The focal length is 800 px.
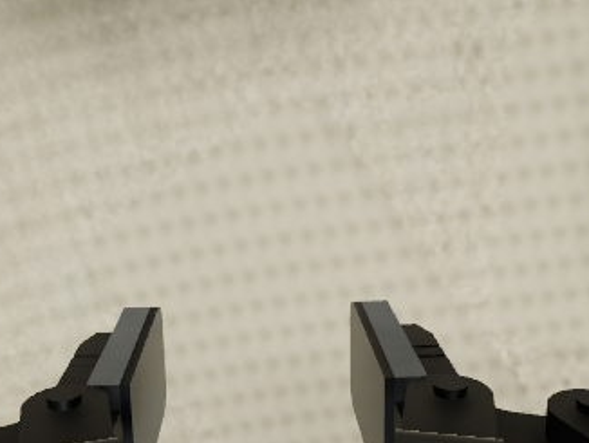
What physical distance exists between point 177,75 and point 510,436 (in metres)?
0.186

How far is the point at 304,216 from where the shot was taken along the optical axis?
0.280m

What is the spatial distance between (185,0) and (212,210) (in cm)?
7.1

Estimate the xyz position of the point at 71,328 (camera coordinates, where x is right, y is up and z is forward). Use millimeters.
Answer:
(-80, -38, 286)

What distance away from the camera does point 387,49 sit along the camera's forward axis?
0.268 meters

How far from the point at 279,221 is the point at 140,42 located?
7.7 centimetres

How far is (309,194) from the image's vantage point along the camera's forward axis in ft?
0.914

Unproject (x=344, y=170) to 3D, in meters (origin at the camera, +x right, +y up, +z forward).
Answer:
(0.017, 0.017, 0.277)

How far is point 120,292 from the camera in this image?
28.4cm

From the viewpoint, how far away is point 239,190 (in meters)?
0.277

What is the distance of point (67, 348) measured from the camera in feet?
0.944

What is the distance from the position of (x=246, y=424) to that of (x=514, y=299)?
0.108 metres

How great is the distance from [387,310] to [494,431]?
0.047m

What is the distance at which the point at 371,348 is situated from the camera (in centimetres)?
13.3

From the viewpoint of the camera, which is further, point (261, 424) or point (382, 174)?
point (261, 424)

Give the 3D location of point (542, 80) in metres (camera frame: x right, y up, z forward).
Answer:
(0.084, 0.048, 0.273)

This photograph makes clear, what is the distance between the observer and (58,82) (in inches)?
10.42

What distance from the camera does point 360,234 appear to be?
0.283 metres

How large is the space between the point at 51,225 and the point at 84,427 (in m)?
0.182
